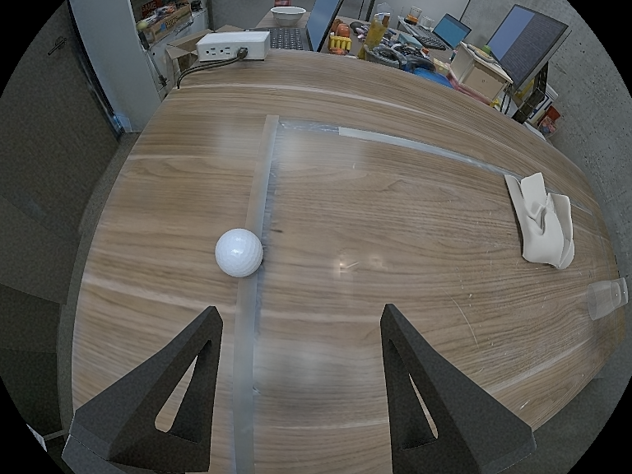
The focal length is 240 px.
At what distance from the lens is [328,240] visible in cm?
24.1

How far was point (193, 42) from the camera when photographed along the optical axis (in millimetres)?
832

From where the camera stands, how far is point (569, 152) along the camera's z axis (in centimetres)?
61.5

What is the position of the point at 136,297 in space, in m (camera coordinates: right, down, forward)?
(-0.183, 0.061, 0.188)

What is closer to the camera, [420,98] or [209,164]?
[209,164]

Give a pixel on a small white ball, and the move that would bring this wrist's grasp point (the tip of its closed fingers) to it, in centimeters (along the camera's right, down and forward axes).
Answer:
(241,243), offset (-5.2, -2.9, 8.4)

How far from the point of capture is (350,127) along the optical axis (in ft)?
1.03

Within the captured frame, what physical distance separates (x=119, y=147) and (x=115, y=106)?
31.9 cm

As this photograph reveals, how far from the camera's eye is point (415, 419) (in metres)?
0.07

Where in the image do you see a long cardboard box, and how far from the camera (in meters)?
(155, 32), 0.775 meters

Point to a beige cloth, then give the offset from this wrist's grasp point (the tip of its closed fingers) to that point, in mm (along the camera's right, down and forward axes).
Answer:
[552,222], offset (397, -58, 152)

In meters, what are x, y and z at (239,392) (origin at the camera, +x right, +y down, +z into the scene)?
(-0.068, 0.138, 0.173)

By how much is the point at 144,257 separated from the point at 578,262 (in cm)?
79.7

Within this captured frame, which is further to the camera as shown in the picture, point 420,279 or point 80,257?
point 80,257

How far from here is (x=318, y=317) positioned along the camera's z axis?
0.21 metres

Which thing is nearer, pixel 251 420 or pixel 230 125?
pixel 251 420

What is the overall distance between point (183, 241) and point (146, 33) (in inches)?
60.87

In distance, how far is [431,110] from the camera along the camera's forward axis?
14.78 inches

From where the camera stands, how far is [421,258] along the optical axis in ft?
0.81

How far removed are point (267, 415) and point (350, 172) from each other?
276 millimetres
